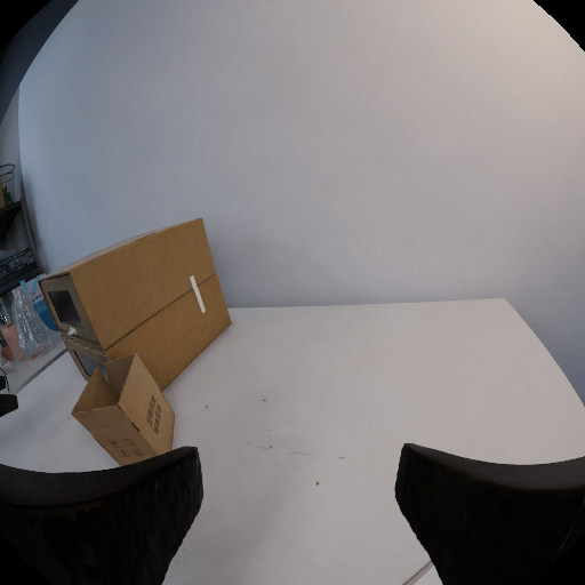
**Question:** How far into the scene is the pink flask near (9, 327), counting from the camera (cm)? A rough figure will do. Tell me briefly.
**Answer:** Somewhere near 60 centimetres.

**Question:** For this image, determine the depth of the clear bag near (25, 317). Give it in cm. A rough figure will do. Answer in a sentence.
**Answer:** The depth is 65 centimetres.

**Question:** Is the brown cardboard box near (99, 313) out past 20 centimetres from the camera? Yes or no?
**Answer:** yes

